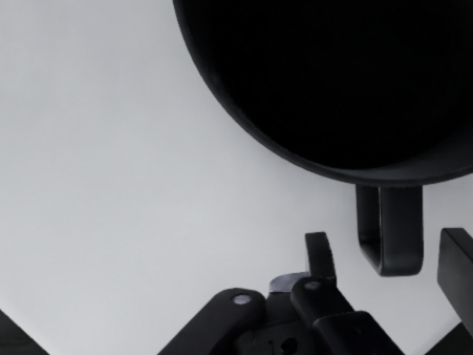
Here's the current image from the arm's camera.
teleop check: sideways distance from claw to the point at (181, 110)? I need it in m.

Left 0.082 m

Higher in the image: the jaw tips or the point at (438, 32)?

The point at (438, 32)

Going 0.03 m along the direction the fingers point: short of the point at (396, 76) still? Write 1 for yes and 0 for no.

1

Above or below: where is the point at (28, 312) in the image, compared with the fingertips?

Below

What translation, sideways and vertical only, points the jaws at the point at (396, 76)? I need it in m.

Right 0.015 m and up 0.055 m

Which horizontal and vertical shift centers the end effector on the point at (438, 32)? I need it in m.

Right 0.032 m and up 0.073 m

